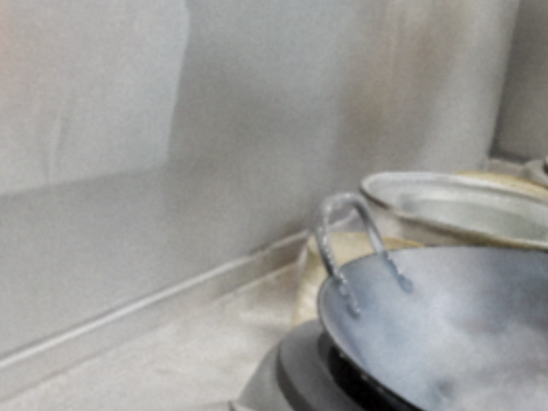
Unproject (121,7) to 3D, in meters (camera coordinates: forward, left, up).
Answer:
(0.968, 0.125, 0.165)

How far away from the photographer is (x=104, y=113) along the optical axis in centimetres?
98.1

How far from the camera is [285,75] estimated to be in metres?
1.30

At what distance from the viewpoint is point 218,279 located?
125.5cm

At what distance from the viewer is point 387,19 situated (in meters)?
1.58

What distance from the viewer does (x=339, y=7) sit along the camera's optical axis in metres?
1.41

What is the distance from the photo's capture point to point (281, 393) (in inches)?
28.67

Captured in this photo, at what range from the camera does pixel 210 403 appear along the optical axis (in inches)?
42.03

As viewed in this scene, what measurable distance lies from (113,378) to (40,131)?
0.948 feet

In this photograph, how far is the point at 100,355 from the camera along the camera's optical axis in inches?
41.66

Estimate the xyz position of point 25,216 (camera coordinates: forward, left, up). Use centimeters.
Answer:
(91.3, 19.2, -0.9)

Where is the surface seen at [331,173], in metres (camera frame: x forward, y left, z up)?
(1.513, -0.077, 0.043)

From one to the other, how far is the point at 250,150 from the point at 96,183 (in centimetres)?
29.9

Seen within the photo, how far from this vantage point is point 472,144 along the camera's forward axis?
220.9 centimetres
